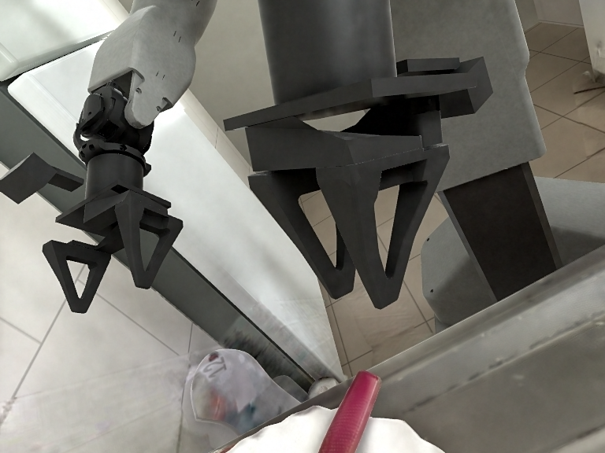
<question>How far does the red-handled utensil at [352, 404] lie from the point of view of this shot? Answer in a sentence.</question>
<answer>That's 0.221 m.</answer>
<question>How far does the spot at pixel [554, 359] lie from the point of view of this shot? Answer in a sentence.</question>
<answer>That's 0.221 m.</answer>
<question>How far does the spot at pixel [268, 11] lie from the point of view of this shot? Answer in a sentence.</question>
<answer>That's 0.164 m.</answer>
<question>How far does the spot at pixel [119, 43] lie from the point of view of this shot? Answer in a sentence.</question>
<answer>That's 0.487 m.</answer>
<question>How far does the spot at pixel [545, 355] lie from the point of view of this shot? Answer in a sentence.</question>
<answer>That's 0.225 m.</answer>
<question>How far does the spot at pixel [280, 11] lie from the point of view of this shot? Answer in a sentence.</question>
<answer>That's 0.158 m.</answer>
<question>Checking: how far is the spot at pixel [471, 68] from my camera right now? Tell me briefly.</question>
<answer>Estimated at 0.216 m.</answer>
